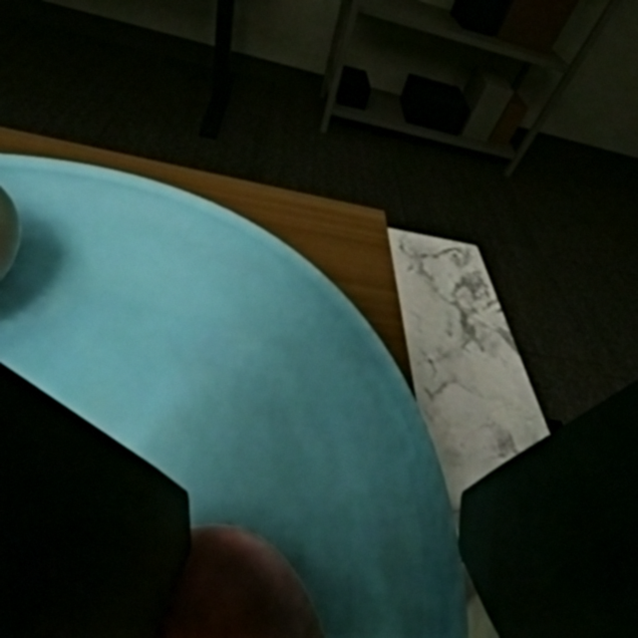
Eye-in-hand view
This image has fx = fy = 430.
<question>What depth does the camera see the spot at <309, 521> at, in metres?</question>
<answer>0.12 m</answer>
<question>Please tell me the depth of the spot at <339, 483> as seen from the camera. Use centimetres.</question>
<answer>13 cm</answer>
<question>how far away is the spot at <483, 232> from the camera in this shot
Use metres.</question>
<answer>1.85 m</answer>
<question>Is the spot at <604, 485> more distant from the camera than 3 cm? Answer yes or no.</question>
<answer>yes</answer>
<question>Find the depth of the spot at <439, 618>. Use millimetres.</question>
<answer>101 mm</answer>
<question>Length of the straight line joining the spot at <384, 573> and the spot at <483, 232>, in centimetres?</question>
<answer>192 cm</answer>
